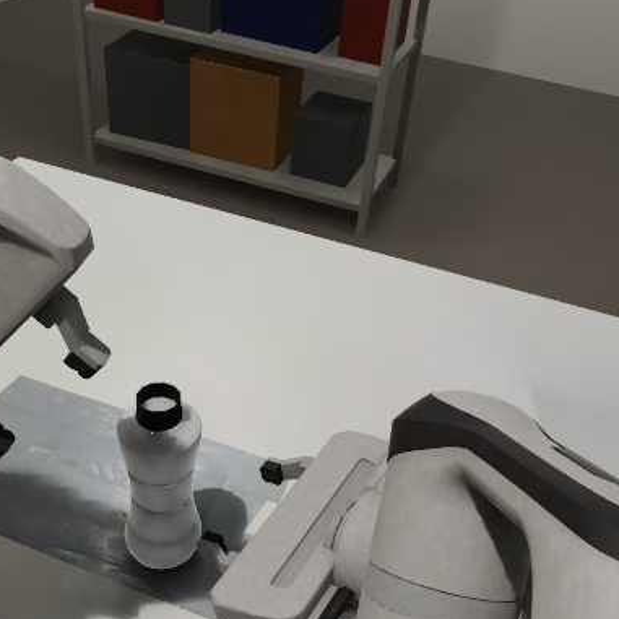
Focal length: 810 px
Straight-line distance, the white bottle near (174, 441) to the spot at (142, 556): 137 mm.
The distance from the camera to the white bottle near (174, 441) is 613 mm.
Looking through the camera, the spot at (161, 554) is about 679 mm away.
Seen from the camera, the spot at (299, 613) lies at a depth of 550 mm.
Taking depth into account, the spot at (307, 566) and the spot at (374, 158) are 2031 mm apart.
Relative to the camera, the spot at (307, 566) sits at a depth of 581 mm.
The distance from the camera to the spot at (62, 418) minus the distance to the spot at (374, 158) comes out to -1661 mm.
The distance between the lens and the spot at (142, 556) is 683 mm.
